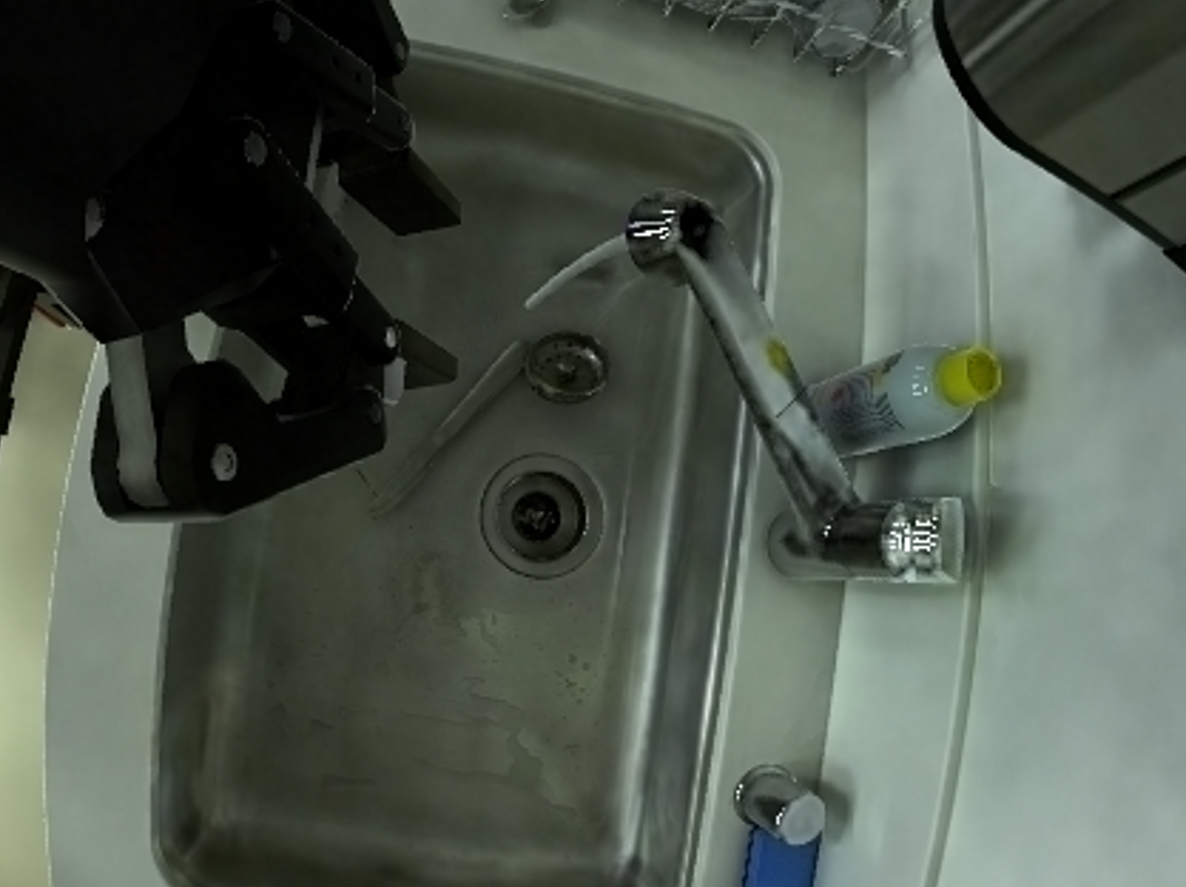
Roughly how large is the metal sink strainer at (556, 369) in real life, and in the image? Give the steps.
Physical span ≈ 7.9 cm
Edges: (523, 369), (607, 369)
Span in the image = 607 - 523 = 84 px
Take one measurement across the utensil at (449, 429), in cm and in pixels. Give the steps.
Physical span ≈ 21.9 cm
Edges: (372, 518), (528, 341)
Span in the image = √((528 - 372)² + (518 - 341)²) = 236 px
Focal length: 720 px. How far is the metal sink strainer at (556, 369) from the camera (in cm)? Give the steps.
Distance = focal length · physical span / span in the image = 720 · 7.9 / 84 = 67.7 cm
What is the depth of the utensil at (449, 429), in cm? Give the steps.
Distance = focal length · physical span / span in the image = 720 · 21.9 / 236 = 66.8 cm
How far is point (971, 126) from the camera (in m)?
0.51
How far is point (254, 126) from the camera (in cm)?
9.5
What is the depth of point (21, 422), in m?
1.05
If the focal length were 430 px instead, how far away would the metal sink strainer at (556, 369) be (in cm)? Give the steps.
Distance = focal length · physical span / span in the image = 430 · 7.9 / 84 = 40.4 cm
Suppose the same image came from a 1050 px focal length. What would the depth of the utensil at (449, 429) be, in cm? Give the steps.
Distance = focal length · physical span / span in the image = 1050 · 21.9 / 236 = 97.4 cm
